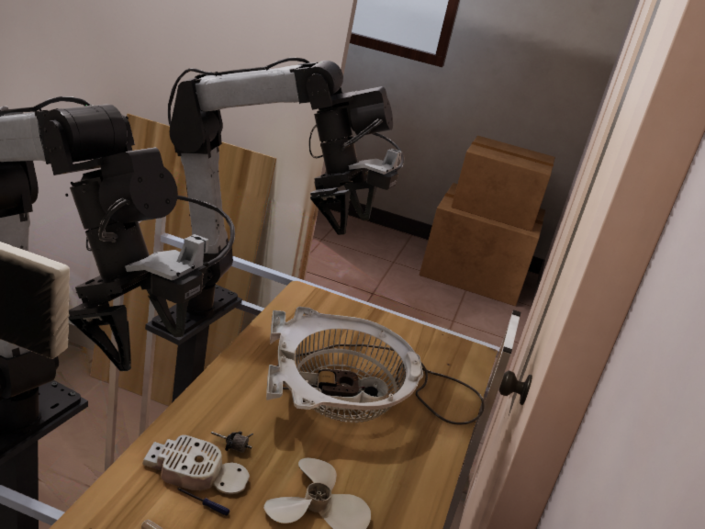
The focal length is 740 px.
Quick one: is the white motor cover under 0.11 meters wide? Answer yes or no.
yes
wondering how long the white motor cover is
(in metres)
0.155
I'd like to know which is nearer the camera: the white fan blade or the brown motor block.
white fan blade
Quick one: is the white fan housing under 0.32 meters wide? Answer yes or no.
yes
